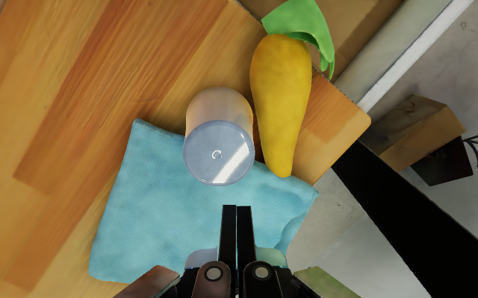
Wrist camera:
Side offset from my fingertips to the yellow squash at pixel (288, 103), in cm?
3.1 centimeters to the right
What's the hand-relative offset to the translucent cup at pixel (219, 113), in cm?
1.0 centimeters to the left, 4.7 centimeters up, 3.4 centimeters forward
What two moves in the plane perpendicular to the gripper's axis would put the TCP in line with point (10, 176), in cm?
17.5 centimeters to the left, 1.7 centimeters down
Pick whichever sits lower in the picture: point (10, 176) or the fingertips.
the fingertips
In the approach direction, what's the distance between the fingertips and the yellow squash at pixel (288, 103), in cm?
roughly 5.2 centimeters
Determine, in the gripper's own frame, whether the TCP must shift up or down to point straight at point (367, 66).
up
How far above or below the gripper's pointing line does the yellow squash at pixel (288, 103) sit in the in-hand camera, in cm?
4.8 centimeters up
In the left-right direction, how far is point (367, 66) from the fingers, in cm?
11.1 centimeters to the right
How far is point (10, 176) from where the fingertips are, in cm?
roughly 19.1 centimeters
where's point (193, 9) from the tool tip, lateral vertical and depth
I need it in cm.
2.8 centimeters to the left, 10.0 centimeters up, 8.8 centimeters forward
